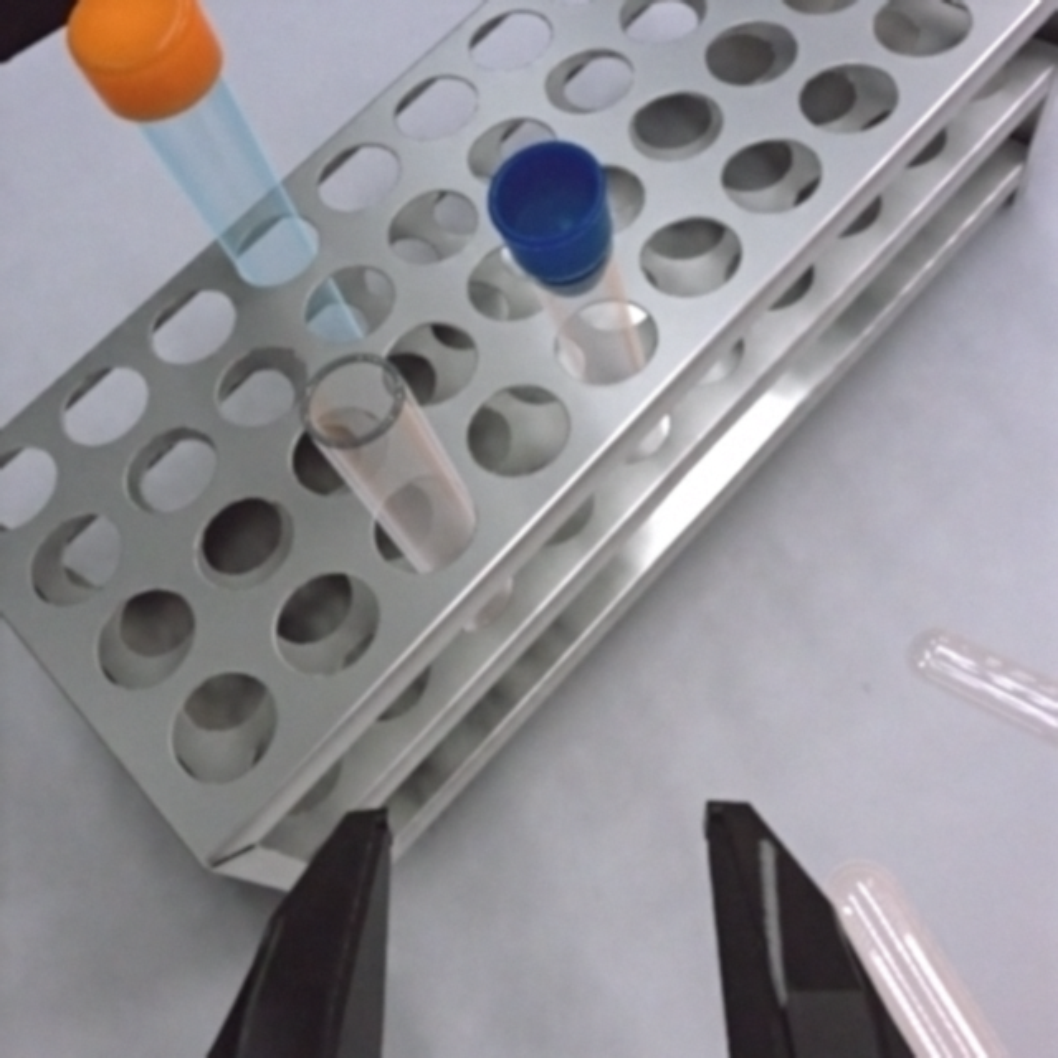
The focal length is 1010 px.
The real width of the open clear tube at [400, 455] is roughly 0.015 m.
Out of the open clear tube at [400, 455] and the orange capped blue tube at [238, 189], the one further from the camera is the orange capped blue tube.
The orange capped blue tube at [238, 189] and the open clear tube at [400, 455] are 0.070 m apart.
